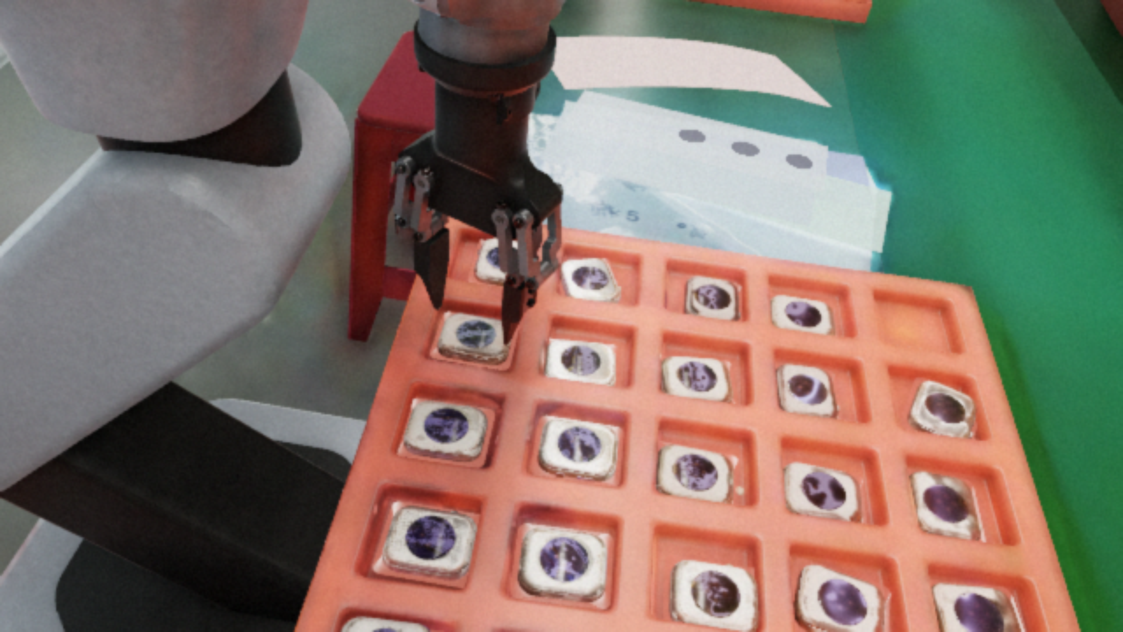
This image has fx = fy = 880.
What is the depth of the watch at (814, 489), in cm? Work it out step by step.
True span ≈ 4.7 cm
Opposite edges: (784, 485), (864, 497)
Span in pixels = √((864 - 784)² + (497 - 485)²) = 81 px
Depth = focal length · true span / span in pixels = 880 · 4.7 / 81 = 51.1 cm
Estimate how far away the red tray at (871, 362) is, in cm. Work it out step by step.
True span ≈ 40.0 cm
Opposite edges: (364, 424), (1015, 424)
Span in pixels = 1015 - 364 = 651 px
Depth = focal length · true span / span in pixels = 880 · 40.0 / 651 = 54.1 cm
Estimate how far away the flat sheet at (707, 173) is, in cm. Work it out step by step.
True span ≈ 23.3 cm
Opposite edges: (551, 135), (813, 200)
Span in pixels = √((813 - 551)² + (200 - 135)²) = 270 px
Depth = focal length · true span / span in pixels = 880 · 23.3 / 270 = 75.9 cm
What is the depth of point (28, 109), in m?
2.028
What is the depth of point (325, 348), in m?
1.591
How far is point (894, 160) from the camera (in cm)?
81.8
